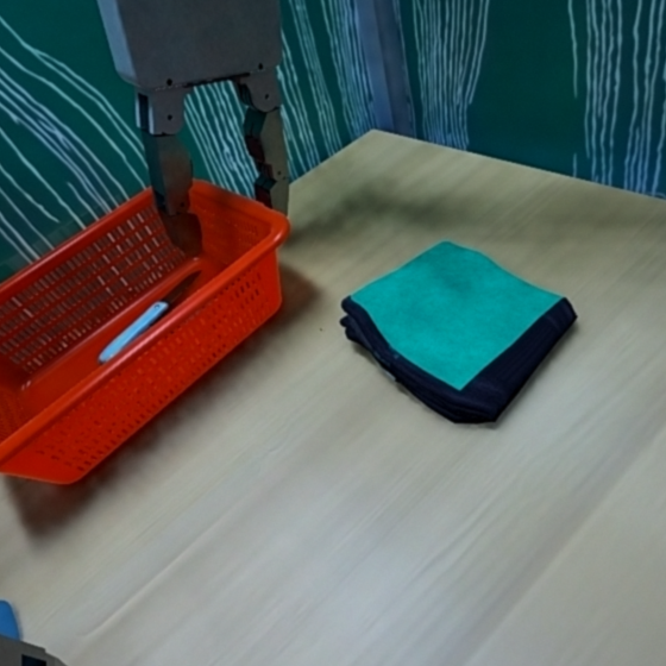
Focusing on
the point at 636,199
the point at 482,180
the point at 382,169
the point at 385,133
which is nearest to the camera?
the point at 636,199

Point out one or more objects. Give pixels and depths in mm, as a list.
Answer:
- red plastic basket [4, 422]: 448 mm
- light blue handled knife [156, 313]: 545 mm
- green cloth [477, 360]: 367 mm

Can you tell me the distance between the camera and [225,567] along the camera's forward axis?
33.9 cm

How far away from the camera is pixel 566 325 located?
377 mm

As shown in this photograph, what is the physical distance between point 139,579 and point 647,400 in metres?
0.404

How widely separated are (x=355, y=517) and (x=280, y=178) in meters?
0.375

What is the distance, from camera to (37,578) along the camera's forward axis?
0.375 metres

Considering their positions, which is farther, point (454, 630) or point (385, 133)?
point (385, 133)

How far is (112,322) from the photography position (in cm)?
58.3

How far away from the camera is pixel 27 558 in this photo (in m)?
0.391

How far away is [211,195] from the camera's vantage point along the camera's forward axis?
523 mm

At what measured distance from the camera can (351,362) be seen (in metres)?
0.437

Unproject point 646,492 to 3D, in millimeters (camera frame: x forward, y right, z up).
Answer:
(297, 202, -103)

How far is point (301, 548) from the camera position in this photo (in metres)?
0.333

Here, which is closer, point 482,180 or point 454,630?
point 454,630

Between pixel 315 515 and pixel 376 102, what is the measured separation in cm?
66.4

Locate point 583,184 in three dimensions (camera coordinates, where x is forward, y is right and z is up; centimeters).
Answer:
(51.6, 28.0, 16.6)

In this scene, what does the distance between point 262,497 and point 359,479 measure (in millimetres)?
81
